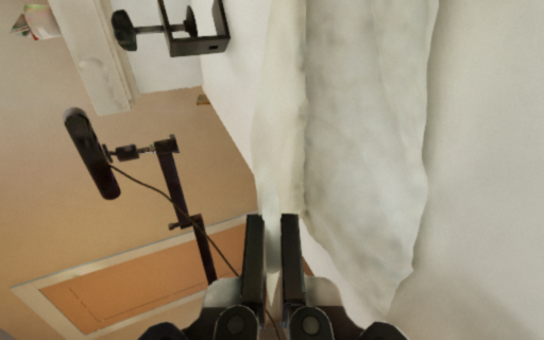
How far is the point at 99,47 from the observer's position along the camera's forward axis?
0.470m

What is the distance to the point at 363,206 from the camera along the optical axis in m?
0.151

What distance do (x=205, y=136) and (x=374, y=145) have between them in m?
1.867

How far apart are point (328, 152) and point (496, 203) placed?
0.096 metres

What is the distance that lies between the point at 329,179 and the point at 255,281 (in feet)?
0.343

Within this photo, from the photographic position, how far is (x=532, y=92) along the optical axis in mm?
76

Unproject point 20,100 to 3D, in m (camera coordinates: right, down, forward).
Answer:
(-1.282, -0.355, 1.380)

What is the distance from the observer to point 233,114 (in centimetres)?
41.3

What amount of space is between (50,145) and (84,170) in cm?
23.3

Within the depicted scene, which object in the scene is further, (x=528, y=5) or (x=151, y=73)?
(x=151, y=73)

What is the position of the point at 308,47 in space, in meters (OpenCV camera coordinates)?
(0.023, -0.076, 0.167)

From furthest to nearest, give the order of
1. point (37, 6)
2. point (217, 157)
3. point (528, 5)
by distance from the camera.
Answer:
point (217, 157) > point (37, 6) > point (528, 5)

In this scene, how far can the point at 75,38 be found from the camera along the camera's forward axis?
45.1cm

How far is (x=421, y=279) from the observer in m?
0.133

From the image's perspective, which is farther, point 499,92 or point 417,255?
point 417,255

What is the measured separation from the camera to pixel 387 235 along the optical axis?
13.7 cm

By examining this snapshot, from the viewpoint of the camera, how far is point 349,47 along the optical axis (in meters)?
0.136
